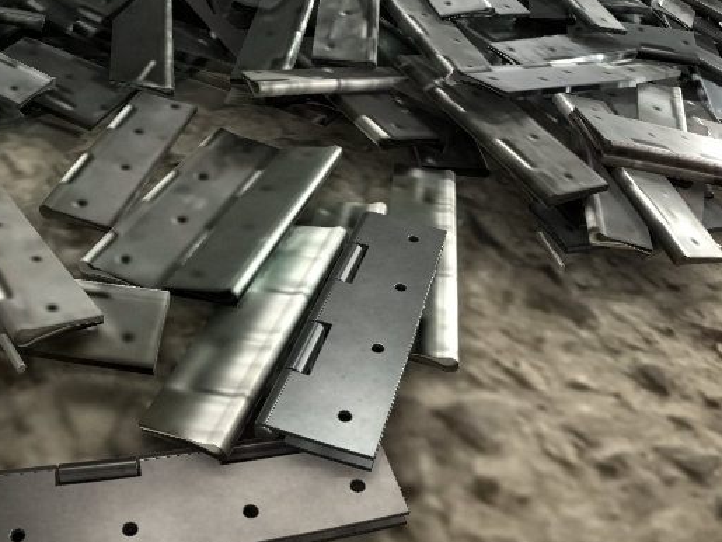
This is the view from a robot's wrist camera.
quick q: the spot at column 445, row 357 under 0.2 m from the cam? (yes/no)
no

Need to know the nearer one: the spot at column 191, row 207 or the spot at column 518, row 494.
the spot at column 518, row 494

How far into the scene is the loose hinge at column 205, row 409, counting from the camera?
roughly 0.212 m

From where this photo was taken, how far away is the dark steel hinge at column 53, row 531?
roughly 0.174 m

Tell me how far into the scene the grey steel hinge at column 352, row 410 sits, measured from the camera.
roughly 0.213 m

Is the spot at column 65, row 424 or the spot at column 230, row 138 the nearer one?
the spot at column 65, row 424

I'd like the distance from the camera to the spot at column 411, row 84.
roughly 0.382 m

